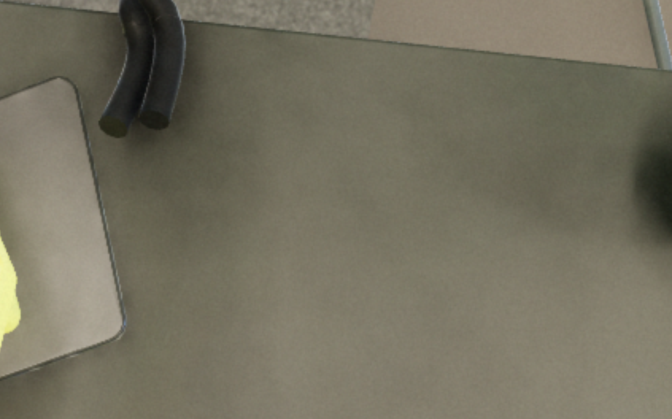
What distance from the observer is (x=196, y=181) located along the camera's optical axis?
1.888 feet

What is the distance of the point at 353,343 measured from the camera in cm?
56.3

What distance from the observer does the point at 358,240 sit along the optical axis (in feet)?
1.869

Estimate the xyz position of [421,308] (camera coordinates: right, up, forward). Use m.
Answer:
(0.025, -0.029, 0.564)

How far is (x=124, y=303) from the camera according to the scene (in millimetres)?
568

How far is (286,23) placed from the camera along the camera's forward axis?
1360 mm

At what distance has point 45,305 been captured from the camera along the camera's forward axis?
564mm

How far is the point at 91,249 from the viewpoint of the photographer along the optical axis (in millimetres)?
567

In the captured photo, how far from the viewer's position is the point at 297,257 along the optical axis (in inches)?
22.40

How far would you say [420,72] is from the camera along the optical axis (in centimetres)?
58.1

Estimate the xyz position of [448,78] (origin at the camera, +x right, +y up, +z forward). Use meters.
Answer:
(0.034, 0.039, 0.580)

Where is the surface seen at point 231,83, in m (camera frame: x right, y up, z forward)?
(-0.031, 0.038, 0.582)
